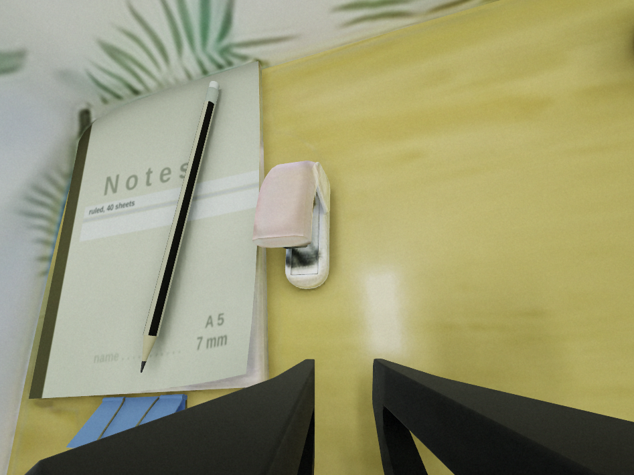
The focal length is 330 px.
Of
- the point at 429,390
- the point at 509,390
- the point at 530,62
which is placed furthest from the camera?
the point at 530,62

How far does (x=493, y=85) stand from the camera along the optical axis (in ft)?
0.603

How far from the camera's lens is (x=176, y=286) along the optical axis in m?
0.190

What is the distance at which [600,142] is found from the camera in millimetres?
158

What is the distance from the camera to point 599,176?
153 millimetres

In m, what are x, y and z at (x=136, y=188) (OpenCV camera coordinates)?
(-0.126, -0.034, 0.226)

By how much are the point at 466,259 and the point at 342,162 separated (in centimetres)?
8.8

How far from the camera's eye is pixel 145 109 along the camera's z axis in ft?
0.826

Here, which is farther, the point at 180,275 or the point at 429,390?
the point at 180,275

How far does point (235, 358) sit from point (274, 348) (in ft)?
0.066

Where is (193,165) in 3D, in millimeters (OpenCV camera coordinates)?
(-78, -45, 204)

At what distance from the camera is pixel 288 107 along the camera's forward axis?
0.220m

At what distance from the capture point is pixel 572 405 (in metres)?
0.128

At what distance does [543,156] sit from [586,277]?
0.063m

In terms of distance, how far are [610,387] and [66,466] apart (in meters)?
0.174

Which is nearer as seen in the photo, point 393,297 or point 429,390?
point 429,390

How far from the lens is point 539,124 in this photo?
0.556ft
